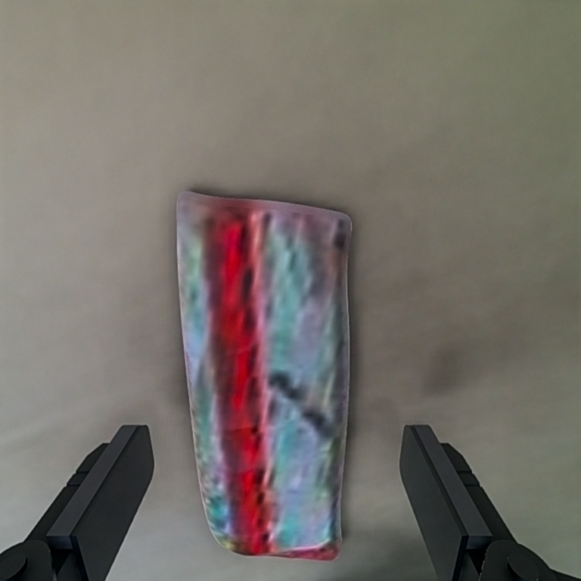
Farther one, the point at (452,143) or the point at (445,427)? the point at (445,427)
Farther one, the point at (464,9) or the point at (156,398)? the point at (156,398)
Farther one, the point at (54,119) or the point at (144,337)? the point at (144,337)
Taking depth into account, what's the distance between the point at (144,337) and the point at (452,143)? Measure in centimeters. 11.9 cm
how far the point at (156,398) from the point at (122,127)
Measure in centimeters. 9.4 cm
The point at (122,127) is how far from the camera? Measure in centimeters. 9.7 cm
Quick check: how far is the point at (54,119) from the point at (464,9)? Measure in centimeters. 11.8 cm
